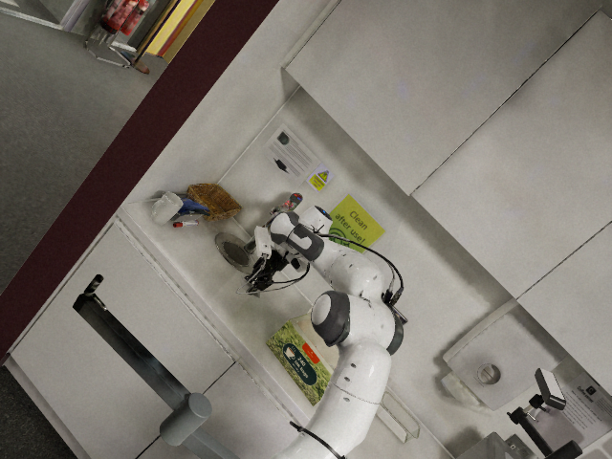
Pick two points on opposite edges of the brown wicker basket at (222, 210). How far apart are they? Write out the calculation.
True size ≈ 18.2 cm
Opposite edges: (196, 185), (228, 218)
Apparent size = √((228 − 196)² + (218 − 185)²) = 46 px
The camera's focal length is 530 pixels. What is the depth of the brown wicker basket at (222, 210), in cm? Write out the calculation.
Depth = focal length × true size / apparent size = 530 × 18.2 / 46 = 209.7 cm
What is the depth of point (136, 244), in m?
1.745
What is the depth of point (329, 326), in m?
1.084
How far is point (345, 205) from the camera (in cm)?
206.4
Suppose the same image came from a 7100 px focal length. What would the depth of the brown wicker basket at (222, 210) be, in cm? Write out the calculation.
Depth = focal length × true size / apparent size = 7100 × 18.2 / 46 = 2809.1 cm
